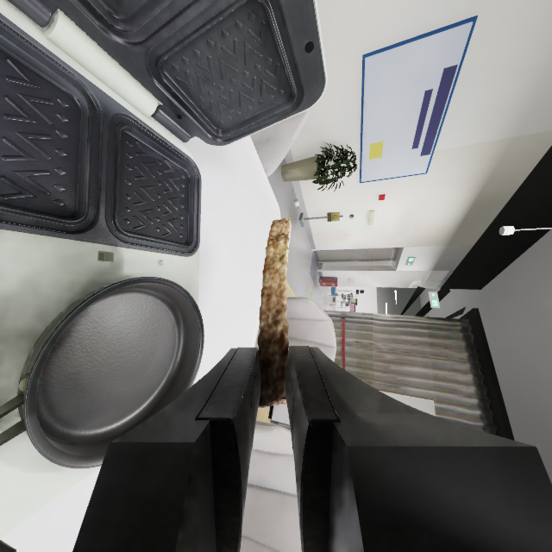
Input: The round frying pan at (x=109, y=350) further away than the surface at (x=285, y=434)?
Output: Nope
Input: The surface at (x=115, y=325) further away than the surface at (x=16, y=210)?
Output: Yep
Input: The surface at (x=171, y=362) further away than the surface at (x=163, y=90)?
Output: Yep
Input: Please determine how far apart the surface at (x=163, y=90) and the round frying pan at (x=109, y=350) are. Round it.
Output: About 26 cm
